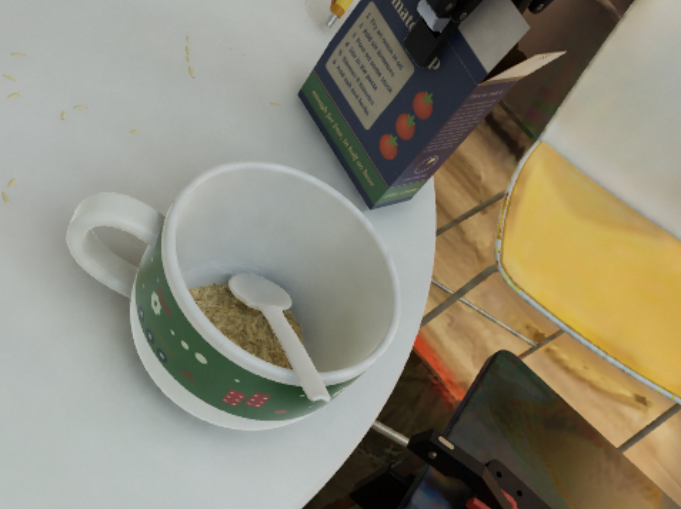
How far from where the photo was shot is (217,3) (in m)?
0.55

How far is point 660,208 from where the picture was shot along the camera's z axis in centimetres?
132.1

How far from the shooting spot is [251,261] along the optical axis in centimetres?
41.4

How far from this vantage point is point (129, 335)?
36.8 centimetres

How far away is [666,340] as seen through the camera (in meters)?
1.12

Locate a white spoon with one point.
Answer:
[273, 310]

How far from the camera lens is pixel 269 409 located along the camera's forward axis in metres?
0.32

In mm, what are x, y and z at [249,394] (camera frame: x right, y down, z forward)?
(-39, 60, 311)

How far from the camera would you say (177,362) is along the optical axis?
315 millimetres

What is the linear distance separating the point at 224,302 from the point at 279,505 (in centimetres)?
10.9

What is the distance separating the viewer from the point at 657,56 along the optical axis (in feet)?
3.80

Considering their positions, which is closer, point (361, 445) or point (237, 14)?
point (237, 14)

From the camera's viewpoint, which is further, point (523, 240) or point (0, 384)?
point (523, 240)

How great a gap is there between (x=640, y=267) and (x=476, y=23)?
929 millimetres

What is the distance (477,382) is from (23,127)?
47.8 cm

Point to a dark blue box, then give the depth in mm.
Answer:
(371, 76), 480 mm

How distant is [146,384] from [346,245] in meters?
0.12

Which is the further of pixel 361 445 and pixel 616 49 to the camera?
pixel 361 445

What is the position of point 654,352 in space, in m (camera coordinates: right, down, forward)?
(0.475, 0.149, 1.084)
